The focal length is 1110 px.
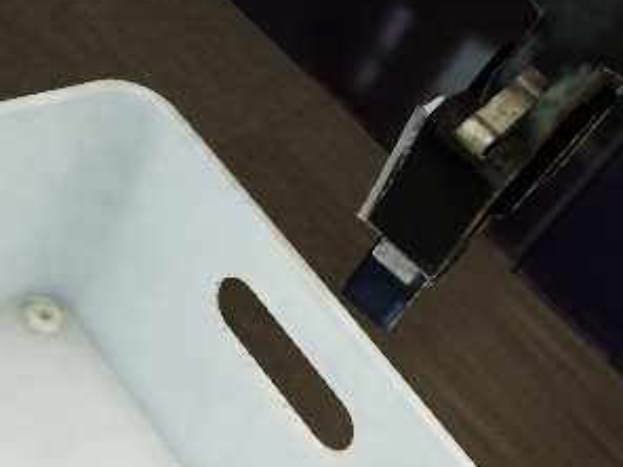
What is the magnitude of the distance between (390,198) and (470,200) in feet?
0.106

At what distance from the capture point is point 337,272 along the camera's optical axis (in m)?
1.861

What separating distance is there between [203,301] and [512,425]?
134.3cm

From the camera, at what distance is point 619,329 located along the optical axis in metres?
1.977

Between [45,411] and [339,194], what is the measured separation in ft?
4.739

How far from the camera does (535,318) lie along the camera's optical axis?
2.014 meters

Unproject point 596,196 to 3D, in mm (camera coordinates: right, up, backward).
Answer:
(496, 64, -1910)

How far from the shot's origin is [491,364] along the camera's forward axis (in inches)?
73.99

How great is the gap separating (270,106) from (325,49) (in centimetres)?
16.9

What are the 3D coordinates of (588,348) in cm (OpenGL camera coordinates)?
(51.4, -21.3, -202.7)

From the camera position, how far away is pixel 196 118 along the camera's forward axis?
195.7 centimetres

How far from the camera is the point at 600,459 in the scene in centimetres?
184.6

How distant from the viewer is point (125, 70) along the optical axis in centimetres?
195.6

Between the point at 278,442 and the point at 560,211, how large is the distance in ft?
4.927

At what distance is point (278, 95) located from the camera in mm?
2104

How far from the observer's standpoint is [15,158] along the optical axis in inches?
20.22

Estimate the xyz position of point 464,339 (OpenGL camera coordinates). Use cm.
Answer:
(26.3, -18.3, -189.0)
